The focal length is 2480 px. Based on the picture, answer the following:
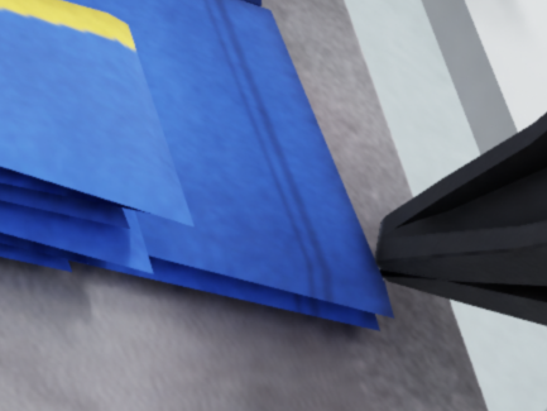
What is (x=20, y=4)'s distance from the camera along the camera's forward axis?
1.331 ft

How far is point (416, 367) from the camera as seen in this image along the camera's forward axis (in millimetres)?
447

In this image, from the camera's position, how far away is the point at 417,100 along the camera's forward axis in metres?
2.25

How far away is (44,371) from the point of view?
1.262ft

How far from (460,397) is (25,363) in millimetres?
97

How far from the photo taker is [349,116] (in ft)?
1.64

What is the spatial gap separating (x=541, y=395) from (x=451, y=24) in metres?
1.45

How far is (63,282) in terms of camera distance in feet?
1.33

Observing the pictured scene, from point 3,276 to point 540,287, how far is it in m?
0.10

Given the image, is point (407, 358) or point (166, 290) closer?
point (166, 290)

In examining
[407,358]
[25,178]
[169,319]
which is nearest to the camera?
[25,178]

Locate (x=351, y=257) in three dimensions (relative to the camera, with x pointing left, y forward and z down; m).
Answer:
(-0.014, 0.443, 0.009)

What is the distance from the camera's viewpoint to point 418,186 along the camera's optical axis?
2134mm

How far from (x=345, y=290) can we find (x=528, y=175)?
0.125ft

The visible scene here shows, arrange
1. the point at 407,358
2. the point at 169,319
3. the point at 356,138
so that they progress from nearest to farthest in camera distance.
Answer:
1. the point at 169,319
2. the point at 407,358
3. the point at 356,138

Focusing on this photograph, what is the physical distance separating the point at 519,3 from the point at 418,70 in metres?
1.70

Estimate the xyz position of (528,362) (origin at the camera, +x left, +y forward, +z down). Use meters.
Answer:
(-0.209, 2.027, 0.128)

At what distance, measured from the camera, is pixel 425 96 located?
226.3cm

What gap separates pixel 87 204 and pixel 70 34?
0.03 meters

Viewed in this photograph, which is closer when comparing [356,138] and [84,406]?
[84,406]

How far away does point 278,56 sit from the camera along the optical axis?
18.91 inches

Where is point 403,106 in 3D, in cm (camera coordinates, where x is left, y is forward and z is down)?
(-11.7, 222.4, -8.8)

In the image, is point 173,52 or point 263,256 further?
point 173,52
